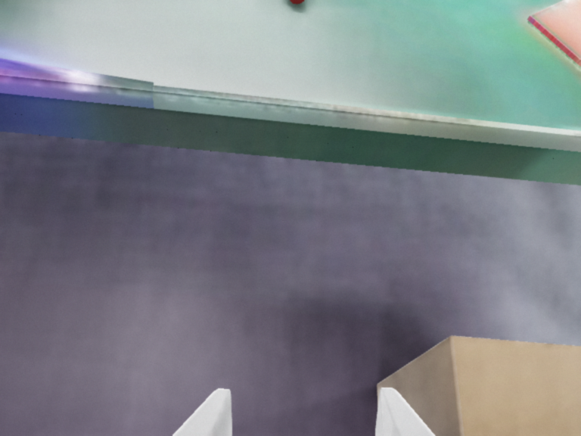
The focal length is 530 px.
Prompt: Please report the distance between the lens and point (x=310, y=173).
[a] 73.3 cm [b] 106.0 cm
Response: b

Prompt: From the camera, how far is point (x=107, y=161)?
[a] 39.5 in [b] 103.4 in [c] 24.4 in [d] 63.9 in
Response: a

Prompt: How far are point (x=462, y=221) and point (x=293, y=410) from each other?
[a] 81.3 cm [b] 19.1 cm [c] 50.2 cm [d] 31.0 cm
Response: c

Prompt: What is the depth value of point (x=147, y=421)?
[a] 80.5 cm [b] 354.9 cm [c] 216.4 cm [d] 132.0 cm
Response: a

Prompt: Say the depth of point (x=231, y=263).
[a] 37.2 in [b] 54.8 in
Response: a

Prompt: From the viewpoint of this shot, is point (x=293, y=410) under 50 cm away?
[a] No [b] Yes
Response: a

